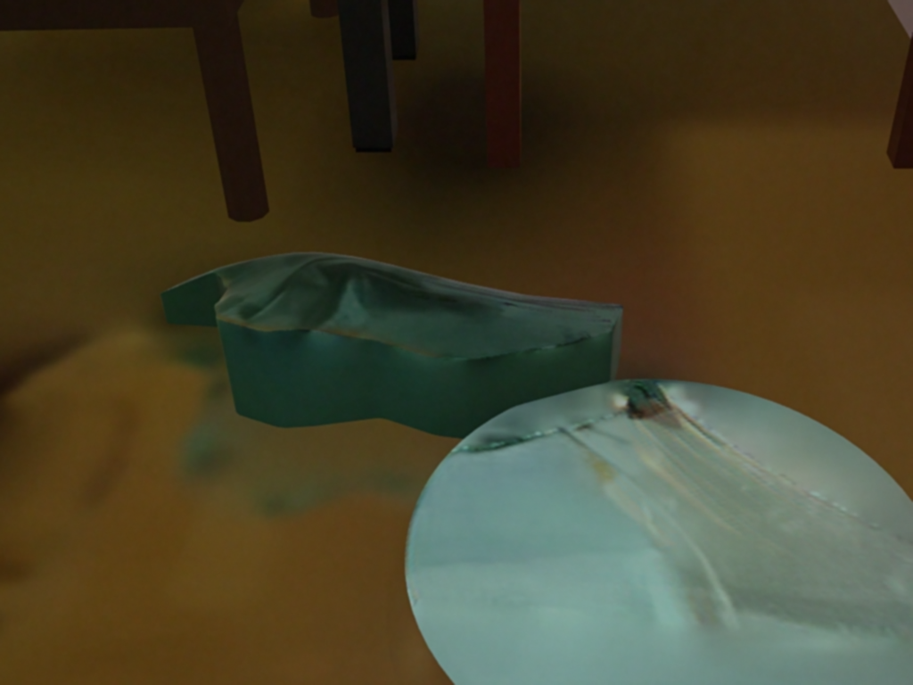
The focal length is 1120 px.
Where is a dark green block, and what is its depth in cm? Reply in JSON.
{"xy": [278, 358], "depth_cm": 95.7}
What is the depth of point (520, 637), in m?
0.774
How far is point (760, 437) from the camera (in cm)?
92.3
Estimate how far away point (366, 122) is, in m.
1.384
